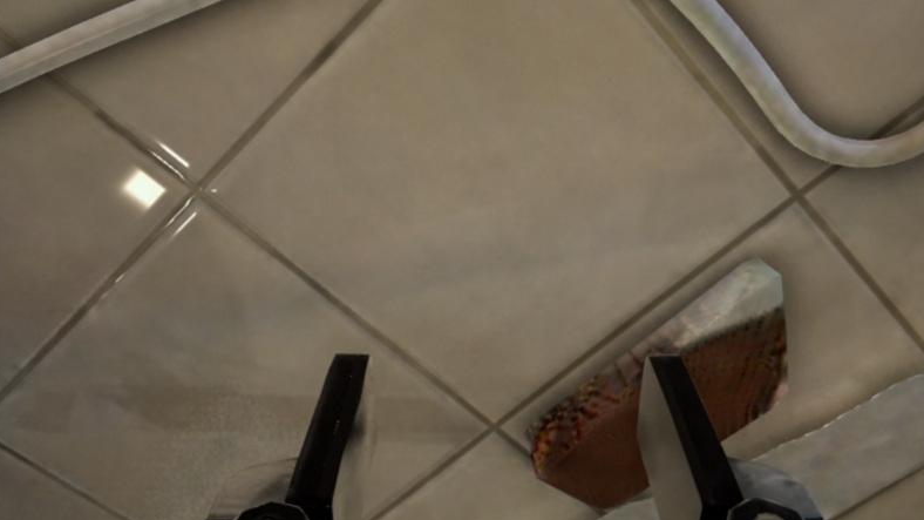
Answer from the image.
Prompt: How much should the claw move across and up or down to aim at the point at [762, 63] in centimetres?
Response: Right 6.0 centimetres, then up 5.2 centimetres

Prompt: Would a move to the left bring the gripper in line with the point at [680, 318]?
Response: Nope

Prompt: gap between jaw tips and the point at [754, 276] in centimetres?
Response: ~8.0 centimetres

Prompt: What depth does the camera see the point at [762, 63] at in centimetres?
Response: ~16.9 centimetres

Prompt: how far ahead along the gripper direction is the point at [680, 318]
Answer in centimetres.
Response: ~5.0 centimetres

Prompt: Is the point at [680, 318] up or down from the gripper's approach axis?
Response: Down

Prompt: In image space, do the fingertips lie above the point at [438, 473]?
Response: Yep

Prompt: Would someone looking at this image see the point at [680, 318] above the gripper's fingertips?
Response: Yep

